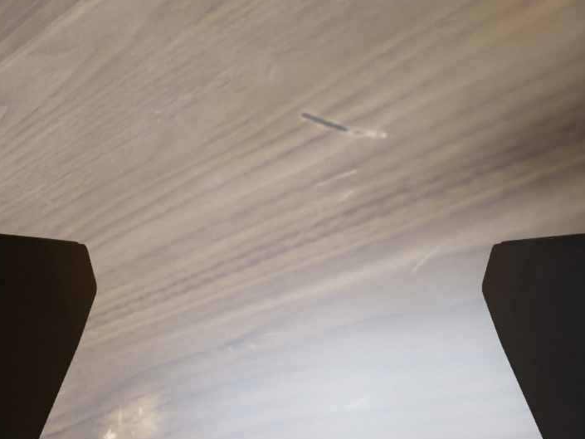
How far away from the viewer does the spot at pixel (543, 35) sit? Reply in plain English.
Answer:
Close to 20.3 centimeters.
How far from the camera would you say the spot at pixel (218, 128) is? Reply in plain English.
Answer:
Around 26.7 centimeters.
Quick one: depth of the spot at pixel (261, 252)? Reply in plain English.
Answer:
The spot at pixel (261, 252) sits about 25.3 centimeters away.
